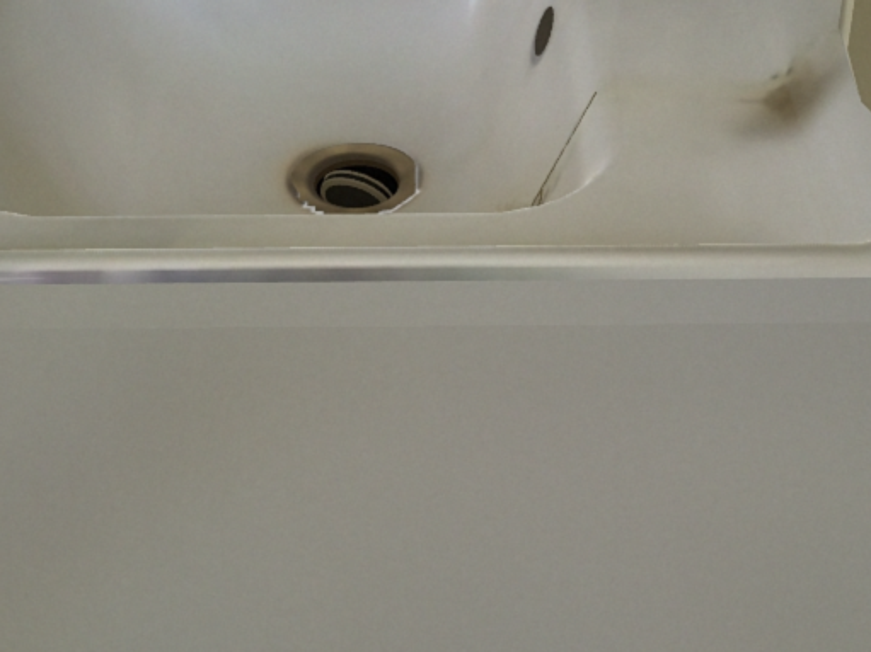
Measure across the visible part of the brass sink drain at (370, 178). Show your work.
True size: about 6.4 cm
Endpoints: (291, 178), (415, 178)
Apparent size = 415 - 291 = 124 px
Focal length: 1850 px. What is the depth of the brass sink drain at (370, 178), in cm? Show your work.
Distance = focal length * true size / apparent size = 1850 * 6.4 / 124 = 95.5 cm
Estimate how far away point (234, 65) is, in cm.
102.3
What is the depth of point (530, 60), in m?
0.912
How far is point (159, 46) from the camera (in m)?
1.015
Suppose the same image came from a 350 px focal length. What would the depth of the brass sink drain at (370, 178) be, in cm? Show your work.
Distance = focal length * true size / apparent size = 350 * 6.4 / 124 = 18.1 cm
